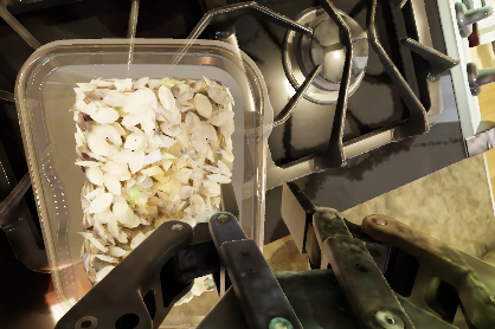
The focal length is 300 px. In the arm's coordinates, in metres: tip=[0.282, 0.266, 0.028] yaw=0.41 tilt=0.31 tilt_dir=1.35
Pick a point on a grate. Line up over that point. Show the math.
Grate: at (7, 211)
Spot straight below the gripper: (253, 197)
Error right in the image ≈ -0.158 m
Error up in the image ≈ -0.014 m
Image right, in the arm's axes = (cos(yaw), sin(yaw)) = (cos(0.41), sin(0.41)) = (0.917, 0.399)
Image up, in the arm's axes = (-sin(yaw), cos(yaw)) = (-0.399, 0.917)
Move = error right * image right + error up * image up = -0.158 * (0.917, 0.399) + (-0.014) * (-0.399, 0.917) = (-0.139, -0.076) m
Goal = tip + move = (0.282, 0.266) + (-0.139, -0.076) = (0.143, 0.190) m
Distance to move = sqrt((-0.139)^2 + (-0.076)^2) = 0.158 m
Lined up before moving (within 0.02 m)? 0.158 >= 0.02, so no
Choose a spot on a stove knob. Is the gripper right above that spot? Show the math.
Stove knob: at (467, 17)
Spot straight below the gripper: (253, 197)
Error right in the image ≈ 0.332 m
Error up in the image ≈ 0.180 m
Image right, in the arm's axes = (cos(yaw), sin(yaw)) = (cos(0.41), sin(0.41)) = (0.917, 0.399)
Image up, in the arm's axes = (-sin(yaw), cos(yaw)) = (-0.399, 0.917)
Move = error right * image right + error up * image up = 0.332 * (0.917, 0.399) + 0.180 * (-0.399, 0.917) = (0.233, 0.298) m
Goal = tip + move = (0.282, 0.266) + (0.233, 0.298) = (0.515, 0.564) m
Distance to move = sqrt(0.233^2 + 0.298^2) = 0.378 m
Lined up (within 0.02 m)? 0.378 >= 0.02, so no
